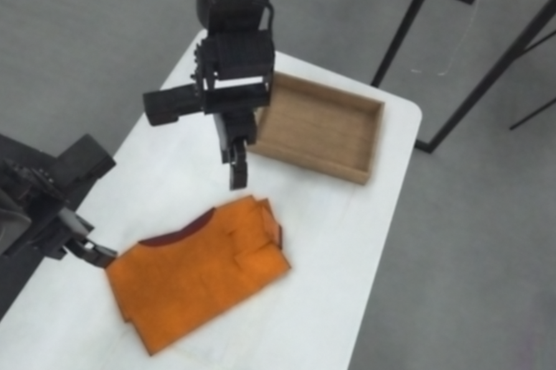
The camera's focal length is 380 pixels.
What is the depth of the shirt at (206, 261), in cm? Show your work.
Real size ≈ 32.8 cm
Endpoints: (120, 313), (275, 220)
Apparent size = √((275 - 120)² + (313 - 220)²) = 181 px
Distance = focal length · real size / apparent size = 380 · 32.8 / 181 = 68.9 cm
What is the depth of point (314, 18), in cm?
212.3
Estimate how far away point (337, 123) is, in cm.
90.0
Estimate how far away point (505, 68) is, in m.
1.347
